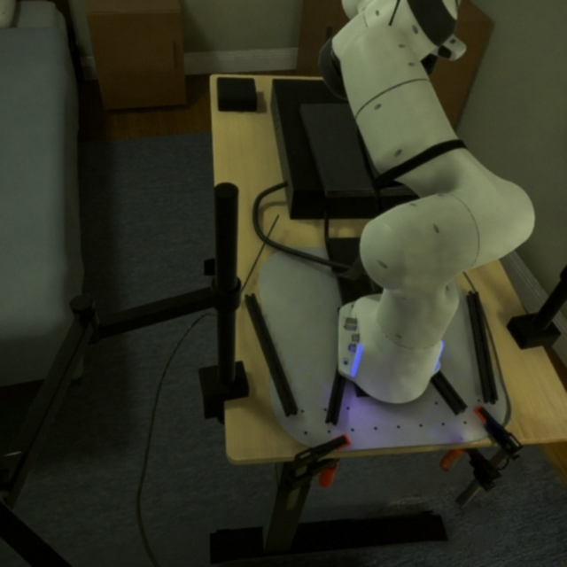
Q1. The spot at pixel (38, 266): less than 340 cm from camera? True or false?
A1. true

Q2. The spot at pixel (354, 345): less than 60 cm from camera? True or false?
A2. false

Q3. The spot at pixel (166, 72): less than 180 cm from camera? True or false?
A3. false

